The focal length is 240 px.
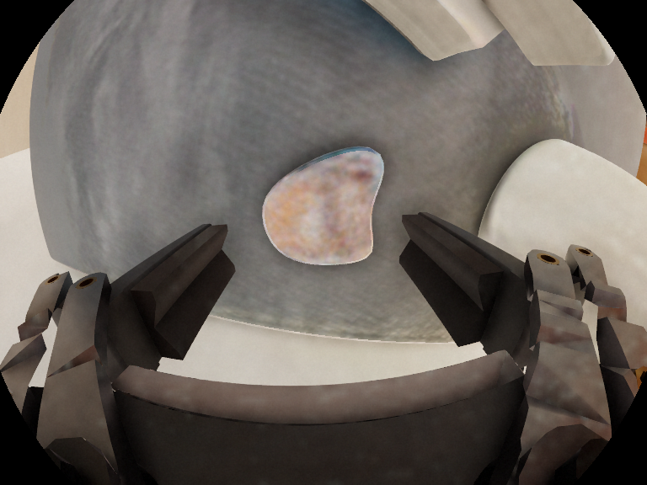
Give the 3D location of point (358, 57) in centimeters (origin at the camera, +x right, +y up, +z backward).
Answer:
(1.5, 7.9, -8.1)

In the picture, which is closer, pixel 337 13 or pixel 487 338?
pixel 487 338

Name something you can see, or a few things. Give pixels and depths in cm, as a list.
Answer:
- flat pinkish ornament (334, 201): 10.8 cm

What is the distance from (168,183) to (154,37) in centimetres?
8.0

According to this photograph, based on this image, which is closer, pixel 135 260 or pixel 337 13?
pixel 337 13

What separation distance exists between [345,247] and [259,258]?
0.152ft

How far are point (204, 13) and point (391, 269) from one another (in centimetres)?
16.7

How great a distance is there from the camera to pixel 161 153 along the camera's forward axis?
0.095 m

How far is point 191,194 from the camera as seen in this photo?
0.350 feet

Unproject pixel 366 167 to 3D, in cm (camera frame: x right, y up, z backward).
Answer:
(1.8, 3.2, -9.8)

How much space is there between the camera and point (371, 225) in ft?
0.381

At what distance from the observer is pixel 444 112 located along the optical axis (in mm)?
92

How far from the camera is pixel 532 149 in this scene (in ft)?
0.301

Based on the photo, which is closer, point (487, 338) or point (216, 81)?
point (487, 338)

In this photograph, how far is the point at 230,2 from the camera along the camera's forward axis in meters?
0.063

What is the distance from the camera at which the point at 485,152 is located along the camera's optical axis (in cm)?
10.1

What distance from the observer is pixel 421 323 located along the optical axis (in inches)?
6.16

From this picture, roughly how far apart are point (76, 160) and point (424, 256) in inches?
7.99
